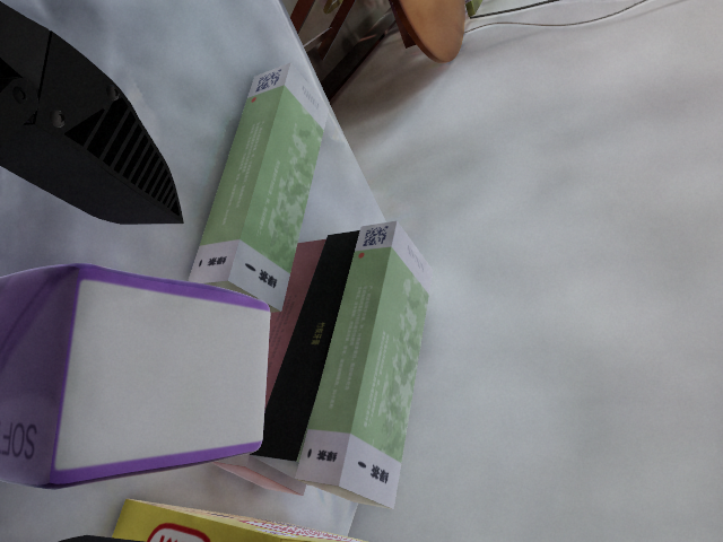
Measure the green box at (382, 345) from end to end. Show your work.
Real span ≈ 18.7 cm
Endpoints: (343, 497), (410, 239)
Span in pixels = √((410 - 343)² + (497 - 239)²) = 267 px
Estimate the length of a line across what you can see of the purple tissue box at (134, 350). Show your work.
Real span ≈ 6.7 cm
Endpoints: (134, 273), (134, 476)
Span in pixels = 476 - 273 = 203 px
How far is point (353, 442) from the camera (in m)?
0.290
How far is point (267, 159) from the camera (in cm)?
34.8
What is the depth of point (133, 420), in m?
0.160
